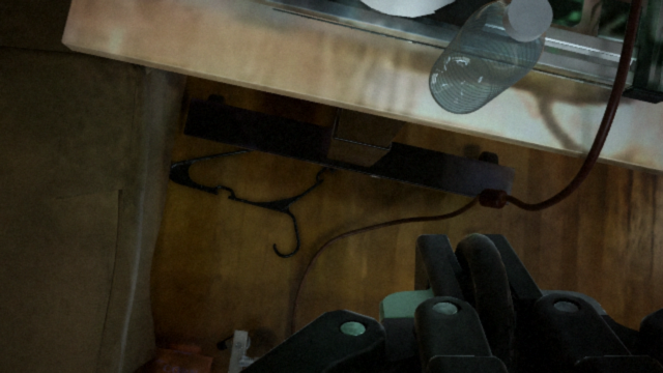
the spot at pixel column 549, row 127 observed depth (meters): 0.63
est. distance the clear plastic bottle seen at column 487, row 45 to the hanger seen at column 182, row 179 (meters): 0.97
the hanger seen at column 182, row 179 camera distance (meters): 1.33
the spot at pixel column 587, row 259 depth from viewpoint (meters): 1.36
